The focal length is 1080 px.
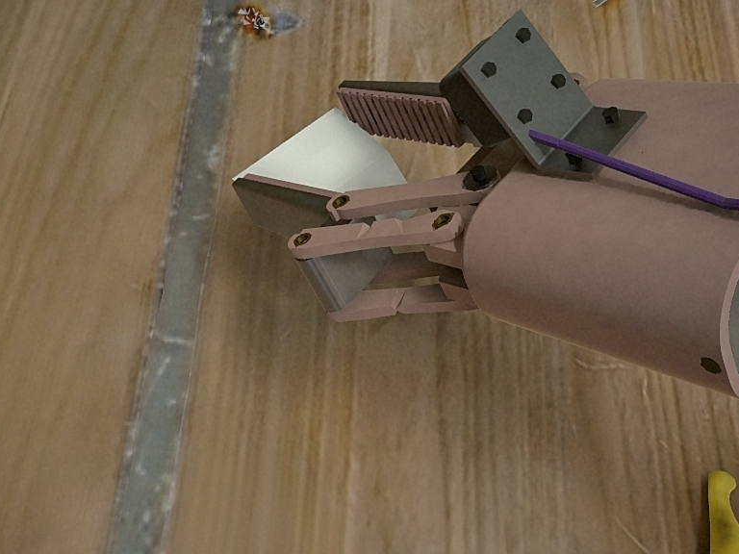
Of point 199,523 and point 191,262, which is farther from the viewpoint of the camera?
point 191,262

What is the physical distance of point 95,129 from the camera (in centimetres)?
48.9

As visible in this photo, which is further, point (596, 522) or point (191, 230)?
point (191, 230)

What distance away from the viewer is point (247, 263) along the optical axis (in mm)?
455

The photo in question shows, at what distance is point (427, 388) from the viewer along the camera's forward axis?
1.409ft

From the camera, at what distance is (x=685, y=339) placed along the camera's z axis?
249mm

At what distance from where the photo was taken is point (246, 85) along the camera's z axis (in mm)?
509

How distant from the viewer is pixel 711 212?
0.255m

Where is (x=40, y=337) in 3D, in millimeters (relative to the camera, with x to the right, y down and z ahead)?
(-132, 24, 429)

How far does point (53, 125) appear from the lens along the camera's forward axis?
0.488m

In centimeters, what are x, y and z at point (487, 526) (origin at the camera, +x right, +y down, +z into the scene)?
(4.4, 9.2, 40.0)

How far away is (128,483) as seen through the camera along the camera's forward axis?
399mm

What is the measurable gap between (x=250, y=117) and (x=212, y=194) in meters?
0.048

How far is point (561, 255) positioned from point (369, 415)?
168mm

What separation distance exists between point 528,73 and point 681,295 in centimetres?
8.1

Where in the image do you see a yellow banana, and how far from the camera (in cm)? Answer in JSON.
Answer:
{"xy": [725, 532], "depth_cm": 39.1}

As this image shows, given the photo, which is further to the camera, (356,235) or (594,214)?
(356,235)

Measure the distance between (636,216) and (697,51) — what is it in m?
0.308
